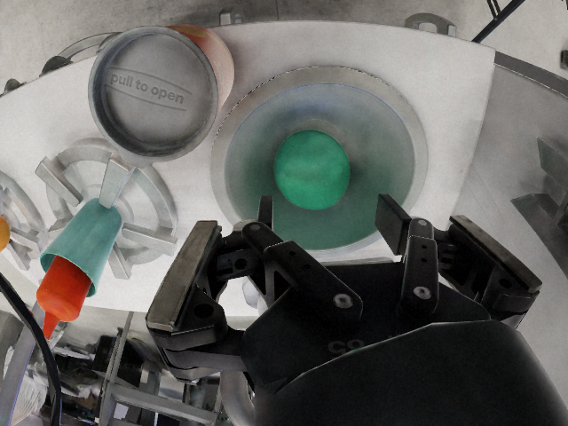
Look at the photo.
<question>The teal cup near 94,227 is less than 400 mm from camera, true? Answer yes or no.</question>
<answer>Yes.</answer>
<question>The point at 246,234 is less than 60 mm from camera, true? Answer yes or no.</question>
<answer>No.</answer>
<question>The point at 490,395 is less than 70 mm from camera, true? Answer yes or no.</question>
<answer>Yes.</answer>
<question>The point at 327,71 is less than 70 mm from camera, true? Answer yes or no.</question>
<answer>No.</answer>
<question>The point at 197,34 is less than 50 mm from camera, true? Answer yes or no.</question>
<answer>No.</answer>
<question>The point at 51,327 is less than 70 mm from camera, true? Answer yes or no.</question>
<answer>No.</answer>
